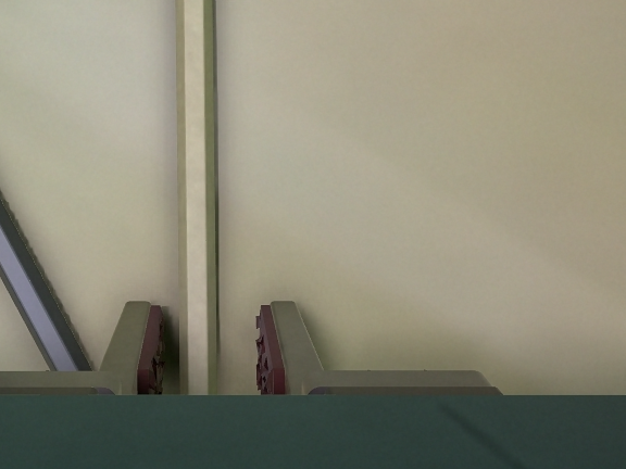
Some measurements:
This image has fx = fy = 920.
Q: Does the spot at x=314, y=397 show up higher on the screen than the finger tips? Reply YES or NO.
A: NO.
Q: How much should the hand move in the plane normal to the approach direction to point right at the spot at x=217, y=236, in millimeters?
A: The gripper should go 2 mm to the right and 21 mm up.
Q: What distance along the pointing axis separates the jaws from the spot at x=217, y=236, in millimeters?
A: Roughly 8 mm ahead of the tips.
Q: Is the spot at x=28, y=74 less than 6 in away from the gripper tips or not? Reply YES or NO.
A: YES
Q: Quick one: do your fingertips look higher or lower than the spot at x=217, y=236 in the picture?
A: In the picture, the fingertips appear lower than the spot at x=217, y=236.
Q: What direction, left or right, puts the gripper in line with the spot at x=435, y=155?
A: That's right.
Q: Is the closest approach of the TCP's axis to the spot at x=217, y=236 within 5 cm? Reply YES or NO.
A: YES
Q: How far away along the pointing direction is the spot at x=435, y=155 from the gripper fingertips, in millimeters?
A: 12 mm.
